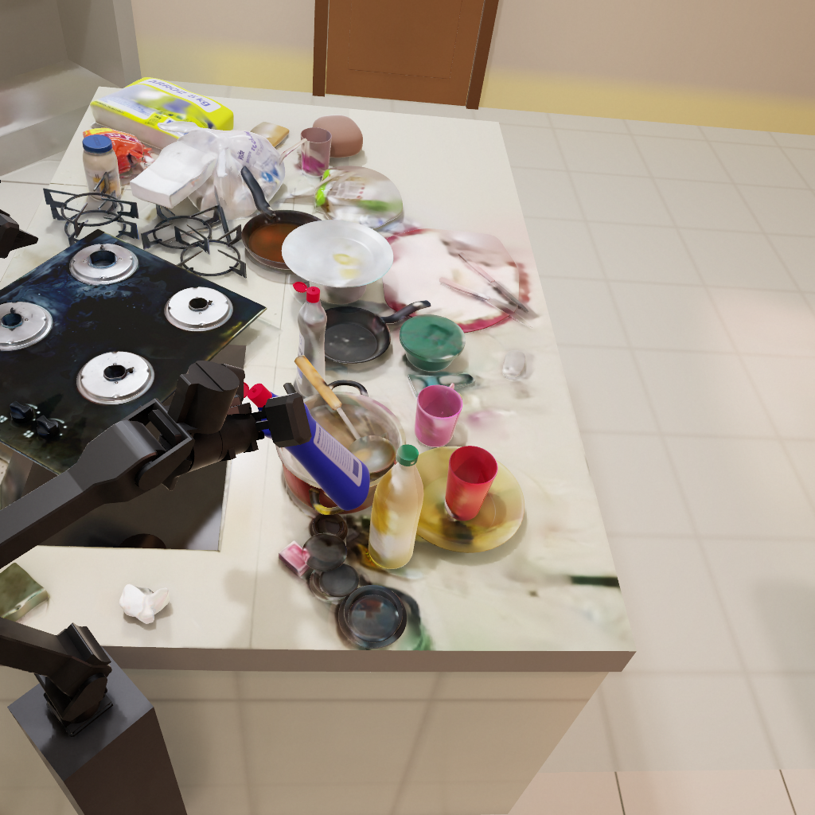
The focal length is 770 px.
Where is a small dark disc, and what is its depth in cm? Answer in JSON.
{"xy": [326, 545], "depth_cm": 128.1}
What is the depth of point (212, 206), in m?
1.859
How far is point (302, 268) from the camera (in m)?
1.658
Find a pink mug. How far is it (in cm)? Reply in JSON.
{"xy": [443, 416], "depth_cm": 151.6}
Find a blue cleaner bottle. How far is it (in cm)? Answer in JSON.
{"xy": [337, 462], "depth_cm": 108.8}
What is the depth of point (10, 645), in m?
0.861
